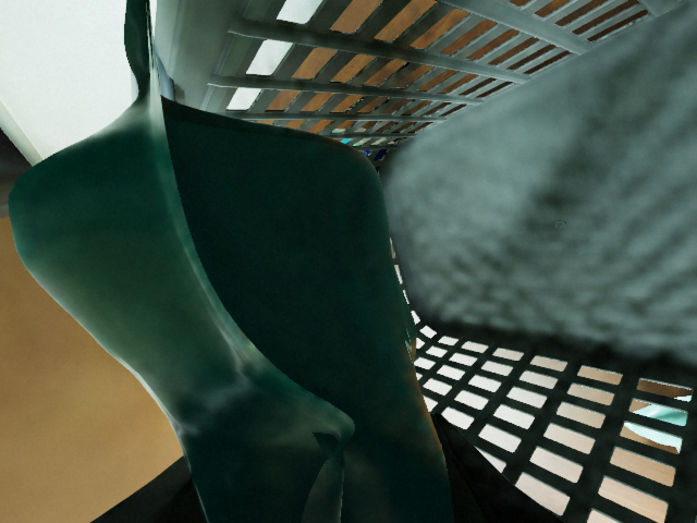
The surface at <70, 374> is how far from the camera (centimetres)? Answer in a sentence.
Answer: From the lens, the surface at <70, 374> is about 68.8 cm away.
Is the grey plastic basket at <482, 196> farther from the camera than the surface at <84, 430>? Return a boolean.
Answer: False
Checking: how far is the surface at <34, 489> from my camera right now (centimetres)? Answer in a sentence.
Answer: In this image, the depth of the surface at <34, 489> is roughly 62.8 cm.
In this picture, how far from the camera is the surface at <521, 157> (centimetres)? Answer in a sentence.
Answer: Seen from the camera, the surface at <521, 157> lies at a depth of 25.7 cm.
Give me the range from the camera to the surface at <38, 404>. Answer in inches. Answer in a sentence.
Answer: The surface at <38, 404> appears at a camera distance of 25.7 in.
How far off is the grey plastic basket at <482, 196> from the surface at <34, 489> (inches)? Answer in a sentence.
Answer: The distance from the surface at <34, 489> to the grey plastic basket at <482, 196> is 39.2 in.
